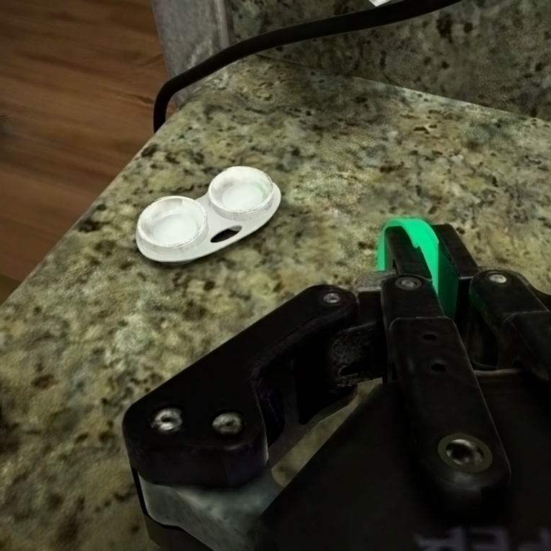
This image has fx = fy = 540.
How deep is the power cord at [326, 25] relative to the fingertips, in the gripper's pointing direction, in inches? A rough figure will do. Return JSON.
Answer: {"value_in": 3}
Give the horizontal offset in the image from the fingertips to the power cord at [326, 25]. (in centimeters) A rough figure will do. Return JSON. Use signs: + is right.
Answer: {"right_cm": -3}
